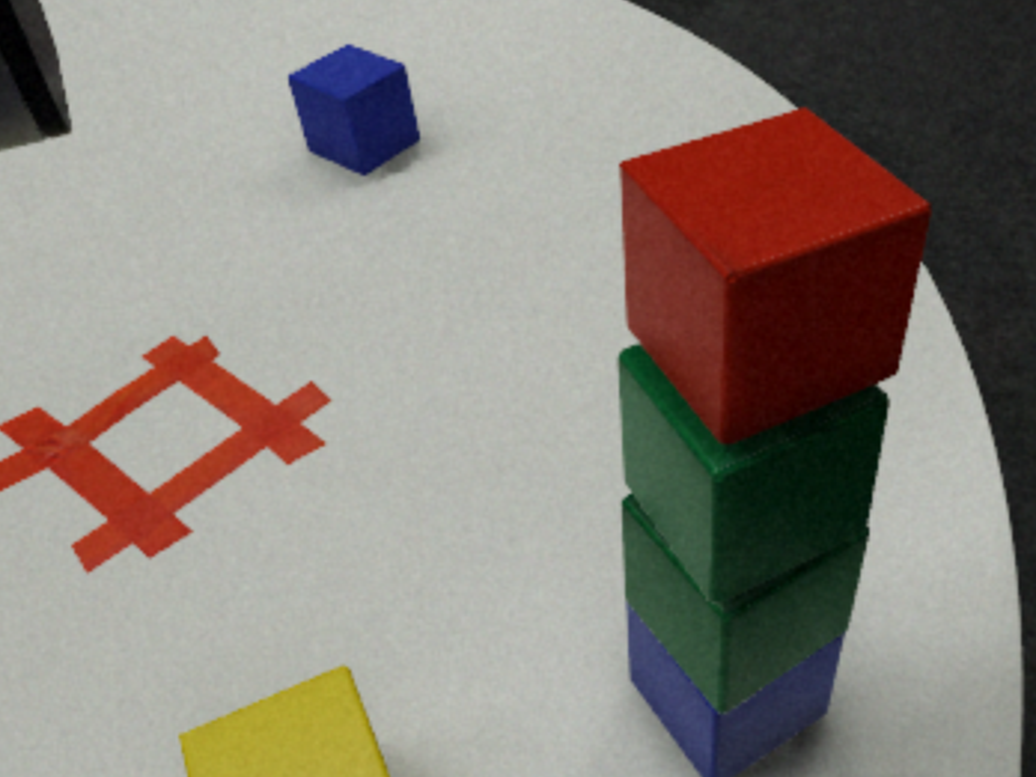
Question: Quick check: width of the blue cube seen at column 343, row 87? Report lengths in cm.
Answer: 6.5 cm.

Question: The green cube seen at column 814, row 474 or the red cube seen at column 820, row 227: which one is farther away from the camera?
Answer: The green cube.

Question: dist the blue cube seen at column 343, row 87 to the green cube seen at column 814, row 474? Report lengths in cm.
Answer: 42.3 cm.

